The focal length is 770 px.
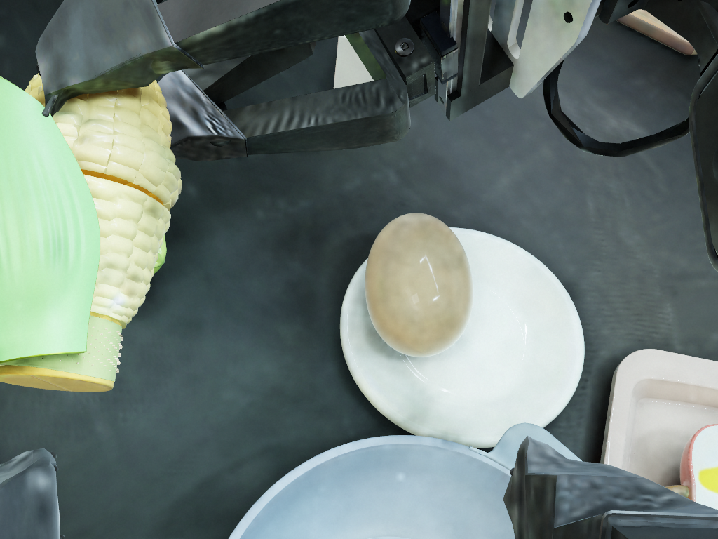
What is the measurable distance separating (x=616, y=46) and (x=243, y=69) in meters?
0.294

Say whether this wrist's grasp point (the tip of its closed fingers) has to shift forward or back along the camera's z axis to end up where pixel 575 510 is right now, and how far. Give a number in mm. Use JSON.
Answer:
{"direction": "back", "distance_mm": 22}

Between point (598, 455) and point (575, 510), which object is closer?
point (575, 510)

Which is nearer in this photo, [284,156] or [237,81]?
[237,81]

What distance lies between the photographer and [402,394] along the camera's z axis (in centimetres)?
29.8

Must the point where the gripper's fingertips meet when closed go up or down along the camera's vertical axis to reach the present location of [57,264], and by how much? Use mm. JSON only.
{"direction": "up", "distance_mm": 26}

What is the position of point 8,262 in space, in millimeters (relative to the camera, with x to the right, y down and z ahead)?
(-67, -1, 148)

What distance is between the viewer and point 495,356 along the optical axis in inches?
12.43

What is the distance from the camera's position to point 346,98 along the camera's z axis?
7.89 inches

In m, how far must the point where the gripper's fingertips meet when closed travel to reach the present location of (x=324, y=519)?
0.175

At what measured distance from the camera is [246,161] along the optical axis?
1.189 ft

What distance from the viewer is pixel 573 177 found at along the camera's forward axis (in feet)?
1.237

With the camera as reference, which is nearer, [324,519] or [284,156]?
[324,519]

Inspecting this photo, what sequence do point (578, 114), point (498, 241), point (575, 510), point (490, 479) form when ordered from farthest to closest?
point (578, 114) → point (498, 241) → point (490, 479) → point (575, 510)

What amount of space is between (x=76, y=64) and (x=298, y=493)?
0.486ft

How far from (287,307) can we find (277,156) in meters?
0.082

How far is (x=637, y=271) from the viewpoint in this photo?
0.350m

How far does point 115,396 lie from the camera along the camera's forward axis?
295 millimetres

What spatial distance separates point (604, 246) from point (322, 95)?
20.1cm

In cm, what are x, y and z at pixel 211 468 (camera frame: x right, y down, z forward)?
(-5.4, 7.3, 28.4)

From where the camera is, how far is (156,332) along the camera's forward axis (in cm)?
31.1

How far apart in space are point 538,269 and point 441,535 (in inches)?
4.77

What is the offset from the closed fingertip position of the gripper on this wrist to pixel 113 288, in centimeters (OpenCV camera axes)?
(-4.2, -2.1, 6.4)

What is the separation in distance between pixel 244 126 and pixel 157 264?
12.0 centimetres

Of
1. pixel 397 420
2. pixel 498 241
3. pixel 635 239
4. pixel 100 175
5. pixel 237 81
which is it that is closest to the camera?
pixel 100 175

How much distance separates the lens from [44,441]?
0.283m

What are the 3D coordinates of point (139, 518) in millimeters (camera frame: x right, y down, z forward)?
(-77, 88, 272)
